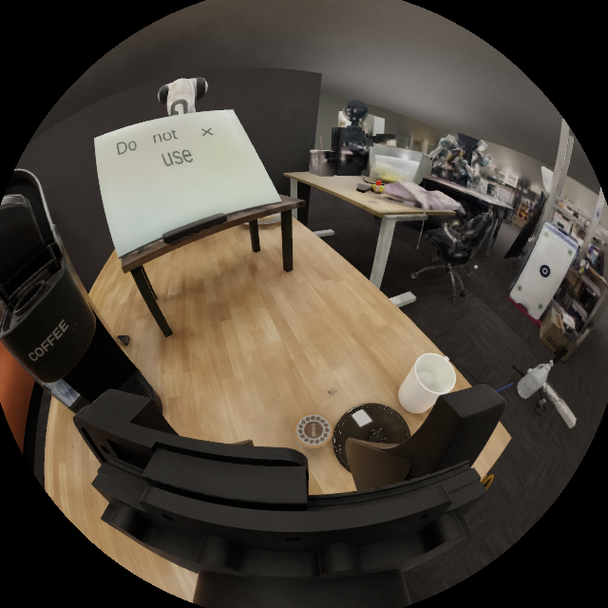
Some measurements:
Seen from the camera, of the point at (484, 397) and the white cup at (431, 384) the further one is the white cup at (431, 384).
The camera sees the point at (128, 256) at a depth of 301 millimetres.
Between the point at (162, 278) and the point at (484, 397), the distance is 737 millimetres.
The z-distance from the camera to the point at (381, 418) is 291 millimetres.
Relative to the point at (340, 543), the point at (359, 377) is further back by 343 millimetres.
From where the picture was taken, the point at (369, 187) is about 1371 millimetres away.
